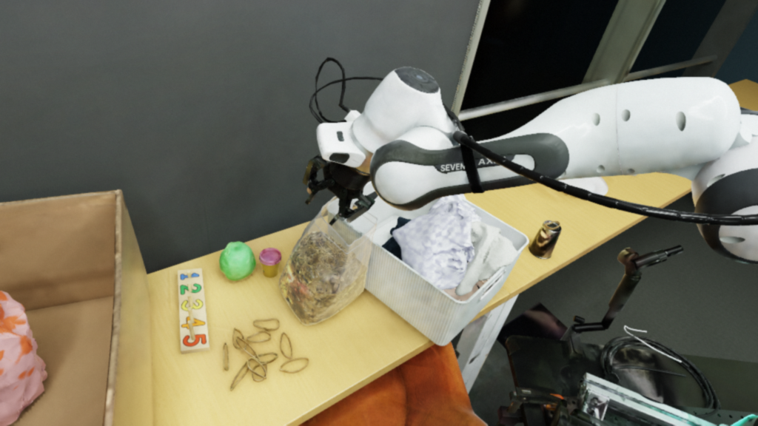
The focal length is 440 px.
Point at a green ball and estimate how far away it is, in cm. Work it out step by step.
Pixel: (244, 265)
Edge pixels: (224, 248), (250, 274)
Size in pixels = √((250 - 224)² + (274 - 248)²) = 37 px
Actual size ≈ 8.0 cm
Depth = focal length · actual size / size in pixels = 440 · 8.0 / 37 = 95.1 cm
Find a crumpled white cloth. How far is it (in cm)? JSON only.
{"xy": [492, 257], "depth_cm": 90.4}
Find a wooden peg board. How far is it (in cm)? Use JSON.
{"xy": [193, 306], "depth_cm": 89.0}
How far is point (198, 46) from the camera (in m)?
0.779
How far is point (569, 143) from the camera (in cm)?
50.1
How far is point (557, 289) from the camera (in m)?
2.166
